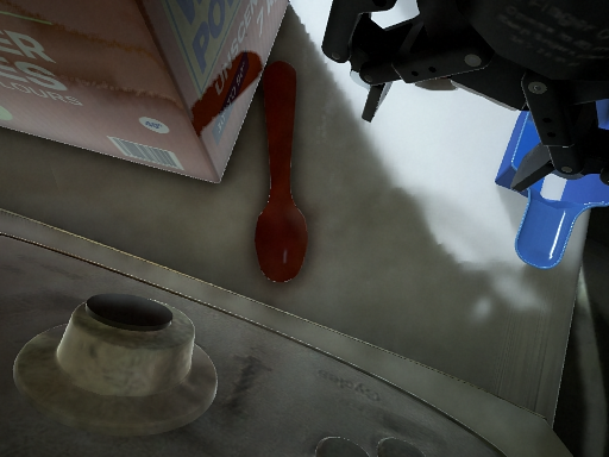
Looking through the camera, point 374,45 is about 20.1 cm away.
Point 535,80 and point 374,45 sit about 7.6 cm from each other.
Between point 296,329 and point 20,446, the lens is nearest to point 20,446.
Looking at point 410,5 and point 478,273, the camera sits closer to point 478,273.
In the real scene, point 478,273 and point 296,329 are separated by 12.2 cm, point to point.
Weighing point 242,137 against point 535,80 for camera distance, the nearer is point 535,80.
